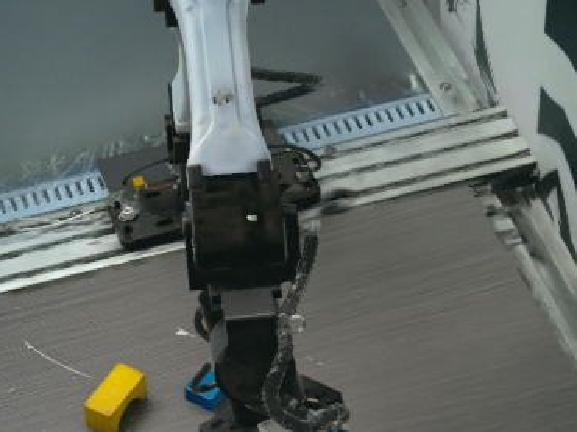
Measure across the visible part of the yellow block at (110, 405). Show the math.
Actual size ≈ 6.5 cm
Edge pixels: (92, 428), (138, 371)
Apparent size = √((138 - 92)² + (428 - 371)²) = 73 px
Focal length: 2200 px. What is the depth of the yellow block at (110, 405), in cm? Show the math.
Depth = focal length × actual size / apparent size = 2200 × 6.5 / 73 = 195.9 cm
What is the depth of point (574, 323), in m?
2.072
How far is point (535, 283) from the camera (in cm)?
206.9
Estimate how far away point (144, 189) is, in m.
2.131
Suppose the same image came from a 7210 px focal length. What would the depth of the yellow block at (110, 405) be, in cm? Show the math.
Depth = focal length × actual size / apparent size = 7210 × 6.5 / 73 = 642.0 cm
